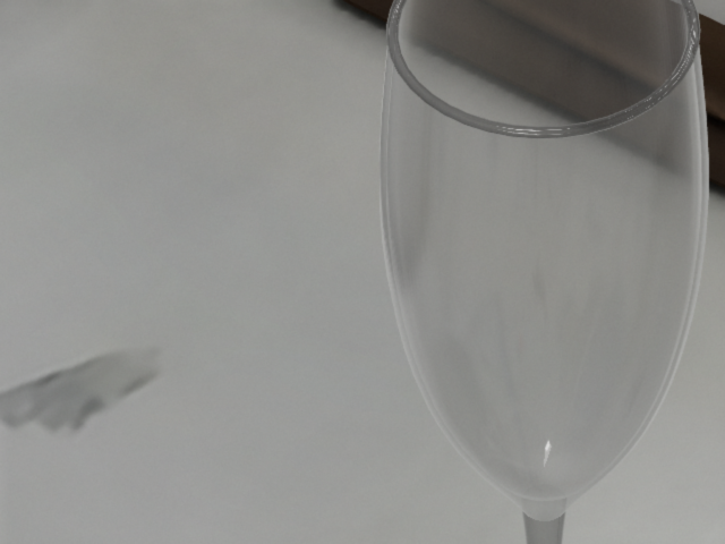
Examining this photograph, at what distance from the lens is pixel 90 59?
76.7 cm

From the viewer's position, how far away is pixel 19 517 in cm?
65.2

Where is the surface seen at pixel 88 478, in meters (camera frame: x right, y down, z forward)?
(-0.070, 0.053, 0.659)

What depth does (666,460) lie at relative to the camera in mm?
653

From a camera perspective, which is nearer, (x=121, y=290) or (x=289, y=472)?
(x=289, y=472)

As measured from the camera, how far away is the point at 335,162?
0.732m

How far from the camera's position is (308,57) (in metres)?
0.762

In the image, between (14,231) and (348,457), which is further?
(14,231)

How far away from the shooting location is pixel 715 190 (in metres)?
0.717

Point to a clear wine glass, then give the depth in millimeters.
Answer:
(583, 171), 437 millimeters

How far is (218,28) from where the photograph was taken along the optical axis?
0.773 meters

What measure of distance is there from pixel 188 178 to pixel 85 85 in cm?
5.2

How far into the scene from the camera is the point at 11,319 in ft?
2.289

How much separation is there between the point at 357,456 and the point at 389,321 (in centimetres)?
4.6

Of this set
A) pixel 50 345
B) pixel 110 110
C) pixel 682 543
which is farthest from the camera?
pixel 110 110

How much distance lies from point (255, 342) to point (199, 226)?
0.047m

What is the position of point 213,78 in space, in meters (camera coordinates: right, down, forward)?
(-0.044, -0.057, 0.758)

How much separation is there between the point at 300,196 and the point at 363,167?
2.1cm
